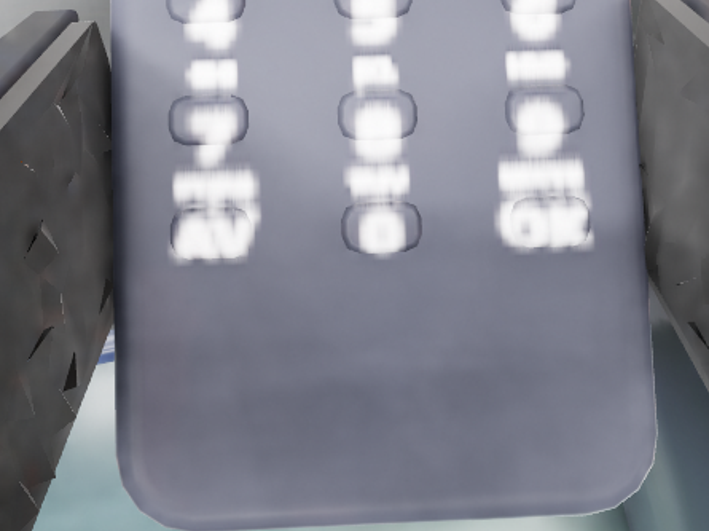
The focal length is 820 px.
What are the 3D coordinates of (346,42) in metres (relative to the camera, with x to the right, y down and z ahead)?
(-0.001, -0.020, 0.072)

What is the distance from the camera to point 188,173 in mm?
72

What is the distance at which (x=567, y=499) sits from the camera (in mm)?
73

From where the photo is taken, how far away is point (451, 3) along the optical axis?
7.2 cm

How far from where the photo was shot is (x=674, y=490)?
59.6 centimetres

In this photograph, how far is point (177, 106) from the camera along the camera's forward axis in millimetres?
71

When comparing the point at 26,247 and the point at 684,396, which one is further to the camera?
the point at 684,396

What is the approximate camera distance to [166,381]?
0.072 metres

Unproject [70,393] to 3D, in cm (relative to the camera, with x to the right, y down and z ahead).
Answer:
(-2.2, 1.0, 6.4)

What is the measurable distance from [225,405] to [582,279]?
3.3cm

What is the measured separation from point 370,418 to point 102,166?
1.27 inches

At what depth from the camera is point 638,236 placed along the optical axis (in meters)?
0.073

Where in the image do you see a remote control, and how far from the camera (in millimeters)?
(273,59), 72 millimeters

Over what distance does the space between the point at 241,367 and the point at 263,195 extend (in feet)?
0.049

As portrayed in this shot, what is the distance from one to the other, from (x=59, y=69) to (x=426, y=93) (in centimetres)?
3.1

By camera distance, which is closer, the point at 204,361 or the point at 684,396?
the point at 204,361

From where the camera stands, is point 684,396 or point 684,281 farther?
point 684,396

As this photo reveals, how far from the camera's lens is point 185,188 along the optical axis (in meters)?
0.072
